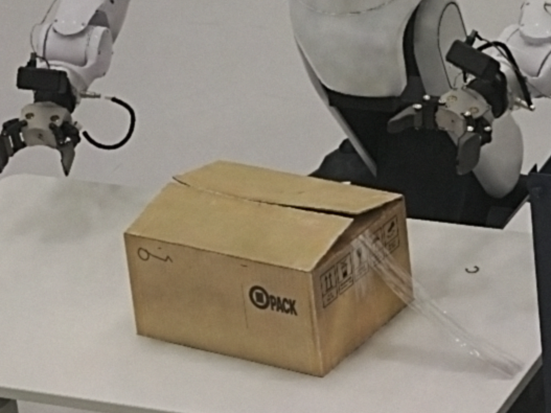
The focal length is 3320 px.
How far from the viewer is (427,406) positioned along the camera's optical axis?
430.5 cm

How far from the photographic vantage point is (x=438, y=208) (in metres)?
5.38

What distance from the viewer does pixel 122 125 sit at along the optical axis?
6675 millimetres

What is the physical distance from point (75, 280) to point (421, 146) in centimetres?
86.4

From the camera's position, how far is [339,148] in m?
5.61

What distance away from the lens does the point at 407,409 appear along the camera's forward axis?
4.30 m

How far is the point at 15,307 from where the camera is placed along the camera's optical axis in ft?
15.32

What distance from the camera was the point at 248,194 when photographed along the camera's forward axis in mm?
4521

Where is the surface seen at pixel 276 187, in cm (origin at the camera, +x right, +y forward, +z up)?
(0.1, 454.2, 2.6)

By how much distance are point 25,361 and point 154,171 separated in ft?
6.45

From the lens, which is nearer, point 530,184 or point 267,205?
point 530,184

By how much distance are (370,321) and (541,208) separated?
25.87 inches

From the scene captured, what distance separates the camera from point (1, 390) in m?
4.47

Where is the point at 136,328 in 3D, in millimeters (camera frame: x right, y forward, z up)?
(-191, 4555, -168)

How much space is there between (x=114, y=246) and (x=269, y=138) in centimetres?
176.2
